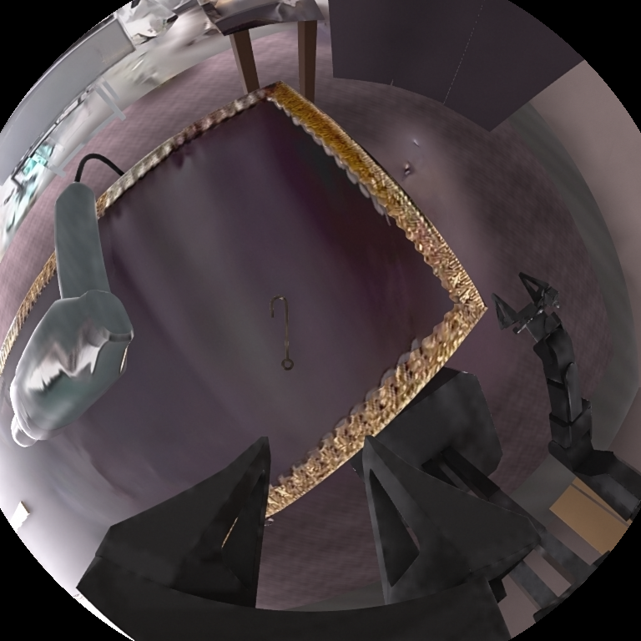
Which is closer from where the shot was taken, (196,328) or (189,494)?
(189,494)

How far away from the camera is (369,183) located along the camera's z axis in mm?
172

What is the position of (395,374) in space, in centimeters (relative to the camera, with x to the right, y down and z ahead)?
(5.2, 3.8, 17.2)

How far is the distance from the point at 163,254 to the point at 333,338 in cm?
14.3

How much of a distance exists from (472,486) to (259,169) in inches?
38.52

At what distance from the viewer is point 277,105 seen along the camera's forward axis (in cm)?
17.1

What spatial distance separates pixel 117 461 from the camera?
161 mm

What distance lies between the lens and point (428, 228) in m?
0.17

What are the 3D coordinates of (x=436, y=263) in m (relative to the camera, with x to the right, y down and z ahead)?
(0.085, -0.042, 0.173)

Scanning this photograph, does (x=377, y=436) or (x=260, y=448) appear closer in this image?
(x=260, y=448)

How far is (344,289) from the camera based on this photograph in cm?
17.1

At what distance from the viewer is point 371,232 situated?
0.567 feet

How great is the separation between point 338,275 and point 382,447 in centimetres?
11.8

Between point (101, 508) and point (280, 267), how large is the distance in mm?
339

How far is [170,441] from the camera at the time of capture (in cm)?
16.4

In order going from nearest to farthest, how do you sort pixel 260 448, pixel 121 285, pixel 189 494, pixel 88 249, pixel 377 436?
pixel 189 494 < pixel 260 448 < pixel 88 249 < pixel 121 285 < pixel 377 436

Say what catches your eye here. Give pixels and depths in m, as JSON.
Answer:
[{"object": "power drill", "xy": [88, 366], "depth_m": 0.110}]

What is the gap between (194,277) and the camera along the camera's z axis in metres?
0.17
